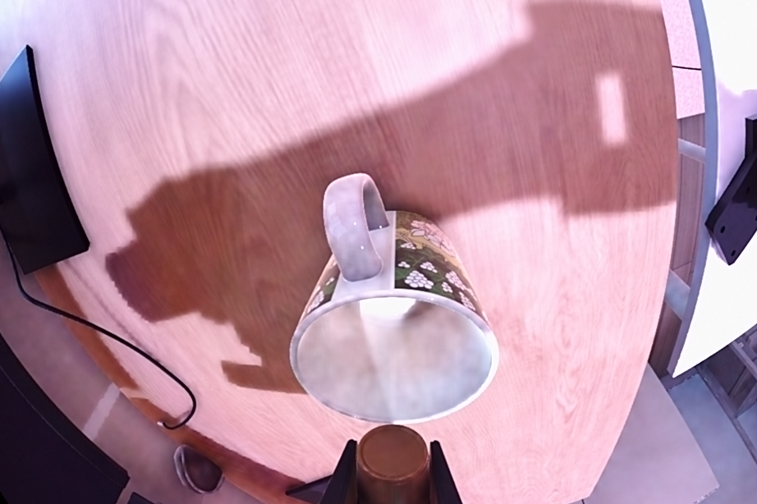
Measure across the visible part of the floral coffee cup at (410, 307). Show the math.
Actual size ≈ 6.6 cm
Edges: (316, 286), (489, 326)
Size in the image = √((489 - 316)² + (326 - 286)²) = 178 px
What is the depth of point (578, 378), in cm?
25.0
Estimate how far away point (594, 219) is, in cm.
18.1
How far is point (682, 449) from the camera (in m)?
0.795
